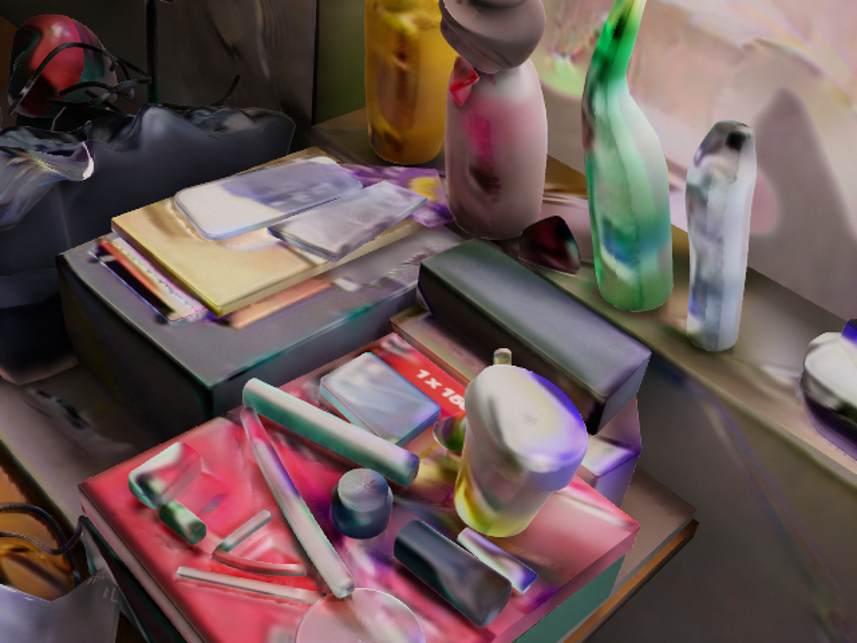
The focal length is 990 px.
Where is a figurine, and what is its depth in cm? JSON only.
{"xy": [501, 44], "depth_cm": 61.2}
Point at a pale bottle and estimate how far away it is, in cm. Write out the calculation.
Location: (711, 185)
Endpoints: (688, 231), (748, 238)
Apparent size = sqrt((748 - 688)^2 + (238 - 231)^2) = 60 px
True size ≈ 3.7 cm
Distance = focal length * true size / apparent size = 990 * 3.7 / 60 = 61.0 cm
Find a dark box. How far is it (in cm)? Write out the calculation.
Location: (498, 294)
Endpoints: (437, 253), (630, 400)
Apparent size = sqrt((630 - 437)^2 + (400 - 253)^2) = 243 px
True size ≈ 16.7 cm
Distance = focal length * true size / apparent size = 990 * 16.7 / 243 = 68.0 cm
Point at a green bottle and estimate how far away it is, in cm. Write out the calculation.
Location: (635, 181)
Endpoints: (584, 160), (662, 152)
Apparent size = sqrt((662 - 584)^2 + (160 - 152)^2) = 78 px
True size ≈ 5.0 cm
Distance = focal length * true size / apparent size = 990 * 5.0 / 78 = 63.5 cm
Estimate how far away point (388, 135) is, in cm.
78.3
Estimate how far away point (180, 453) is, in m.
0.551
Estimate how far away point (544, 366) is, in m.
0.627
